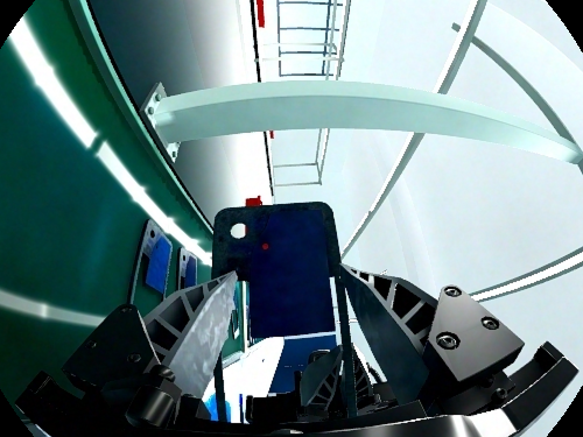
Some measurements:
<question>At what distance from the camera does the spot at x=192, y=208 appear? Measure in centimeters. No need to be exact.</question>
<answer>40 cm.</answer>
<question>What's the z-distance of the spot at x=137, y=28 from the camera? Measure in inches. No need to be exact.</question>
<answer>6 in.</answer>
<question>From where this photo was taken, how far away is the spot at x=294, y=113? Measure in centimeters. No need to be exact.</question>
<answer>26 cm.</answer>
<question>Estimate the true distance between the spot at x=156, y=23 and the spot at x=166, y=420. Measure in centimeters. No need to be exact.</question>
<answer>39 cm.</answer>
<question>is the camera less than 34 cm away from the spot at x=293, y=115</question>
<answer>Yep.</answer>
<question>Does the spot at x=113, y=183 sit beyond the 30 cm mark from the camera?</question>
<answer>Nope.</answer>
